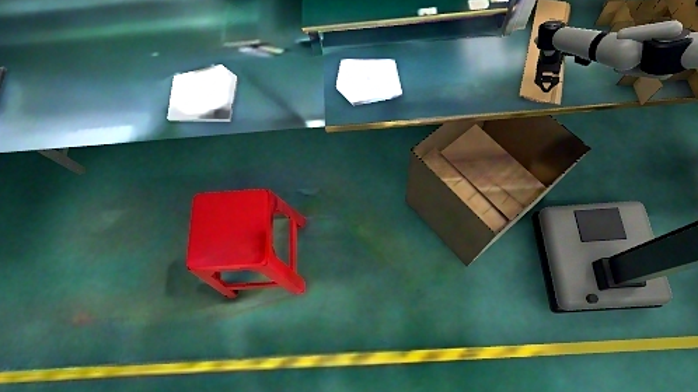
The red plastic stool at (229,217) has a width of 0.48 meters.
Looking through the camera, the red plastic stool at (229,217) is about 1.56 meters away.
